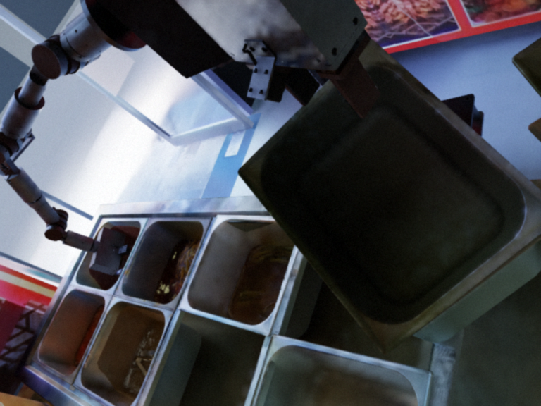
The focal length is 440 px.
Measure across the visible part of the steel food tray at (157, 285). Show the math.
Real size ≈ 26.6 cm
Edge pixels: (144, 304), (179, 217)
Size in the image = √((179 - 144)² + (304 - 217)²) = 94 px
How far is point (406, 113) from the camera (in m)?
0.690
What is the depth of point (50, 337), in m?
1.498
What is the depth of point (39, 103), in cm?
117.3
